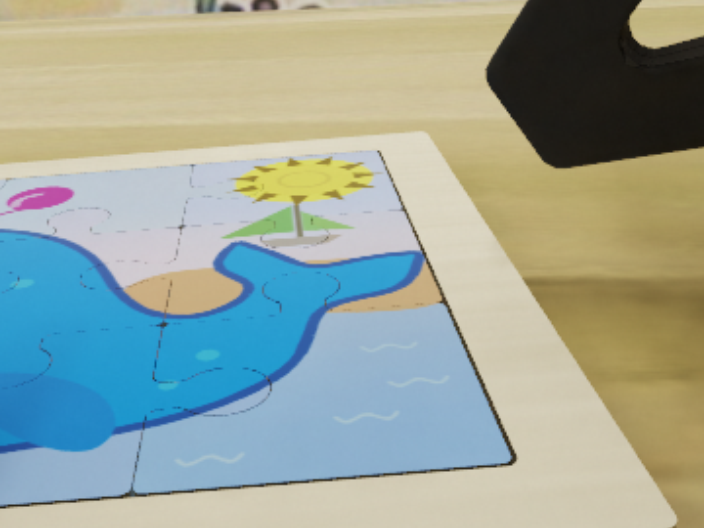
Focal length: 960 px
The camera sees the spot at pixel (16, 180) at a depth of fifteen centimetres.
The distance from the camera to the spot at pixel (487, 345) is ten centimetres.
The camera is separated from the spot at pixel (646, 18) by twenty-nine centimetres.
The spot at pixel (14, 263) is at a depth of twelve centimetres.
